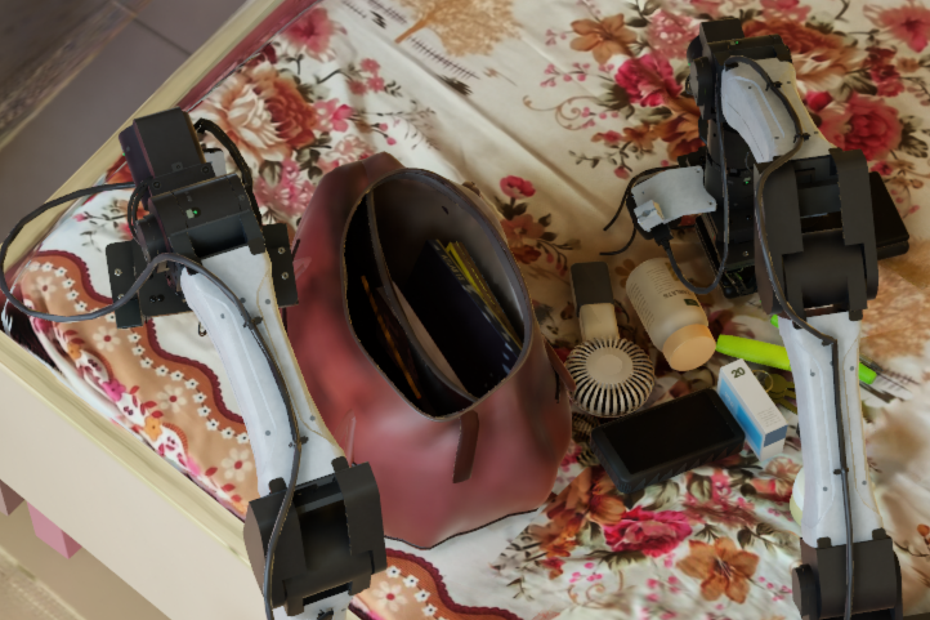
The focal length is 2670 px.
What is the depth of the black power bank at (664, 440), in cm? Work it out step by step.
Actual size ≈ 13.4 cm
Edge pixels: (601, 464), (732, 416)
Apparent size = √((732 - 601)² + (464 - 416)²) = 140 px
Distance from the camera = focal length · actual size / apparent size = 2670 · 13.4 / 140 = 255.6 cm
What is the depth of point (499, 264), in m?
2.421
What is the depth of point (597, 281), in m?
2.564
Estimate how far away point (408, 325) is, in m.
2.335
